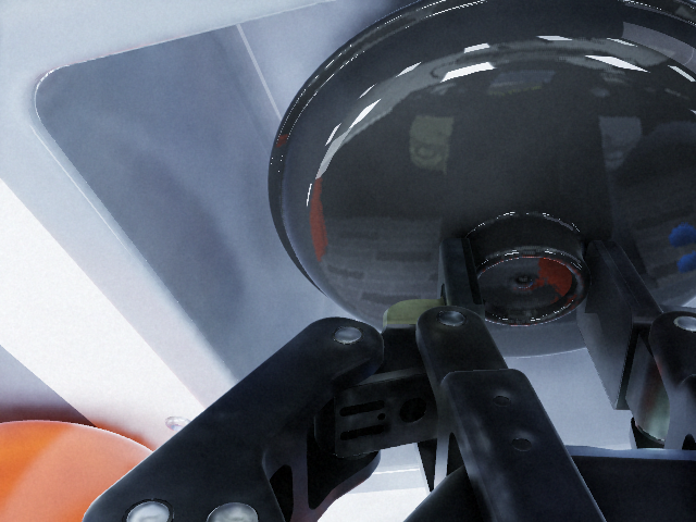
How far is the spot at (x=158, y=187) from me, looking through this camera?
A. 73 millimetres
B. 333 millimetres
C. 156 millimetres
C. 156 millimetres
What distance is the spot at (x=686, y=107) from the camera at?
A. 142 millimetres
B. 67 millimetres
A. 142 millimetres
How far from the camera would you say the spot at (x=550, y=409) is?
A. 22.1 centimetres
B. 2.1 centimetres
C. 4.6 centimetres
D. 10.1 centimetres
A. 22.1 centimetres
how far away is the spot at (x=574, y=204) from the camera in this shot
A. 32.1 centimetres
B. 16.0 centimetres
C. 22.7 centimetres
B. 16.0 centimetres
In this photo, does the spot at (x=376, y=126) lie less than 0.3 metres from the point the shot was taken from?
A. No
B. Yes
B. Yes
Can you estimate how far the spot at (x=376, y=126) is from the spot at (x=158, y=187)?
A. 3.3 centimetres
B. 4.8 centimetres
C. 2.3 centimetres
B. 4.8 centimetres
